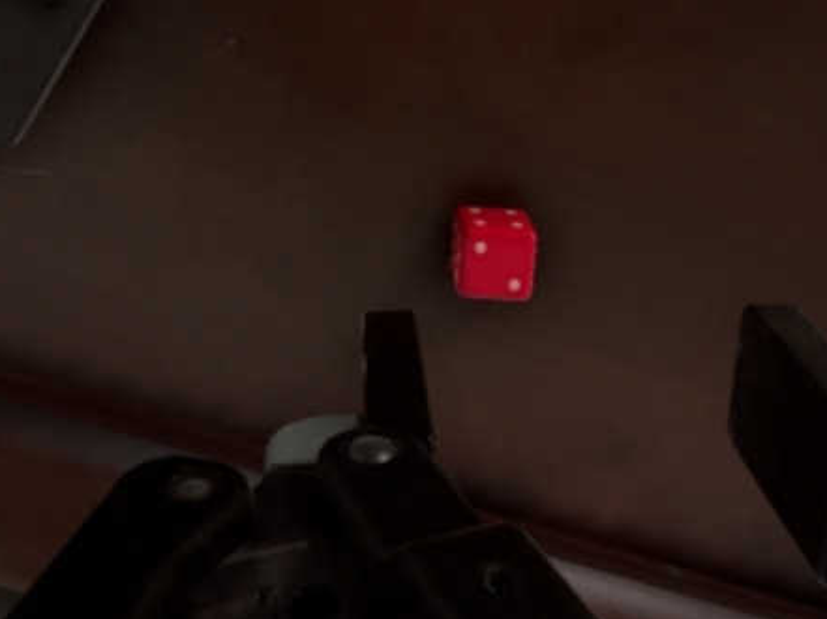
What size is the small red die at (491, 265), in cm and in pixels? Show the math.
Physical size ≈ 1.8 cm
Endpoints: (490, 297), (495, 208)
Size in pixels = √((495 - 490)² + (297 - 208)²) = 89 px
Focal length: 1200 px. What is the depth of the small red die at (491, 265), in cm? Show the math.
Depth = focal length × physical size / size in pixels = 1200 × 1.8 / 89 = 24.3 cm
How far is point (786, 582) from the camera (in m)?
0.276
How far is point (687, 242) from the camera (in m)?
0.244
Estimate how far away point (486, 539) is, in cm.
10.2
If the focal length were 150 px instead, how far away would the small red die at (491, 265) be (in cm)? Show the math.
Depth = focal length × physical size / size in pixels = 150 × 1.8 / 89 = 3.0 cm
